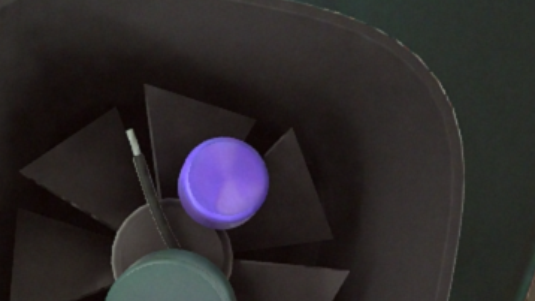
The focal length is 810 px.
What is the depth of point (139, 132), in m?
0.309
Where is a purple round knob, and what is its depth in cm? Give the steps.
Location: (233, 177)
Edges: (189, 215), (255, 149)
Apparent size = sqrt((255 - 189)^2 + (215 - 149)^2) = 93 px
True size: about 2.8 cm
Distance = focal length * true size / apparent size = 810 * 2.8 / 93 = 24.4 cm
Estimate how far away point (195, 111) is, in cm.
26.3
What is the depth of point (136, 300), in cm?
23.4
